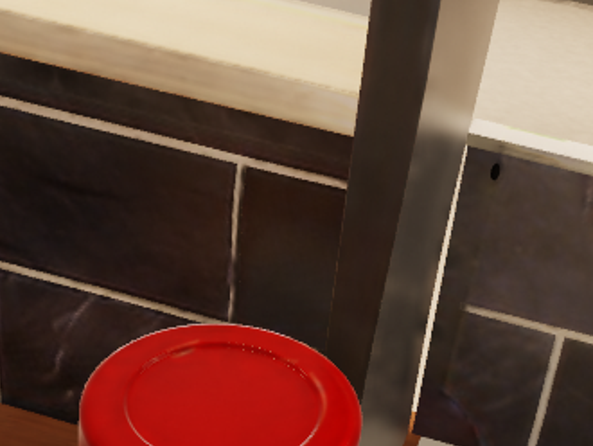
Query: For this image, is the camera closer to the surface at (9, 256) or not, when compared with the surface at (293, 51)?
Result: No
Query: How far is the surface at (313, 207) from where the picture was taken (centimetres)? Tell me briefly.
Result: 25.8 centimeters.
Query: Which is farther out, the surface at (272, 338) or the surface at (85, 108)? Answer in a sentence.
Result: The surface at (85, 108) is farther.
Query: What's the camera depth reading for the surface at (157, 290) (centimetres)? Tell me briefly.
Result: Depth: 28.4 centimeters.
